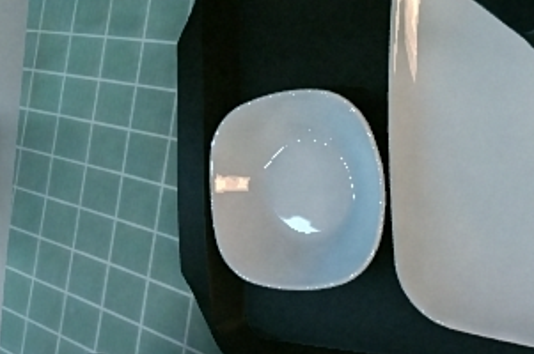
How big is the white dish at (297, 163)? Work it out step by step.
Actual size ≈ 12.7 cm
Opposite edges: (297, 90), (297, 289)
Size in pixels = 289 - 90 = 199 px
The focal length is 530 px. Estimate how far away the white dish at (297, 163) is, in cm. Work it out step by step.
Distance = focal length · actual size / size in pixels = 530 · 12.7 / 199 = 33.8 cm
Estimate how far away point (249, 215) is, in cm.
37.3
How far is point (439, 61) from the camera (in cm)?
32.1
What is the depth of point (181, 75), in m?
0.39
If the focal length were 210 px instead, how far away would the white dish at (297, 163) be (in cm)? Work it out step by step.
Distance = focal length · actual size / size in pixels = 210 · 12.7 / 199 = 13.4 cm
